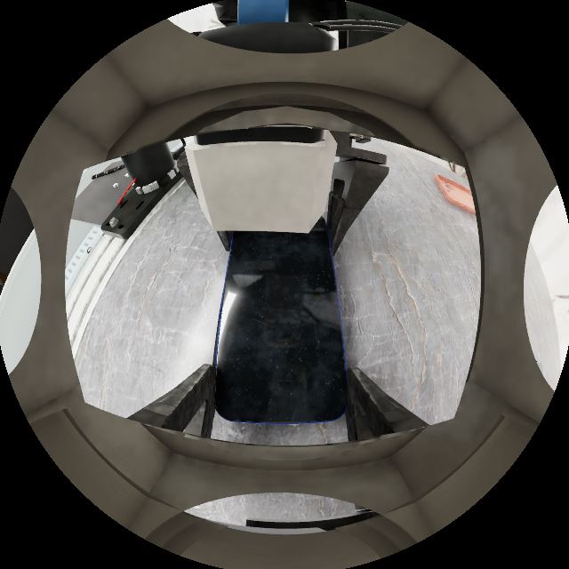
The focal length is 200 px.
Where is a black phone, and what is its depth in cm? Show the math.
Pixel: (267, 280)
Endpoints: (219, 320), (342, 320)
Span in the image = 342 − 219 = 123 px
Physical span ≈ 7.1 cm
Depth = focal length × physical span / span in the image = 200 × 7.1 / 123 = 11.5 cm
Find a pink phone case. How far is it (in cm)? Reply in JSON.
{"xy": [460, 194], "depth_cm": 22.8}
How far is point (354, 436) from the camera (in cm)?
7.2
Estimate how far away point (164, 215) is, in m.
0.189
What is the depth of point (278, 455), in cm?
1.3
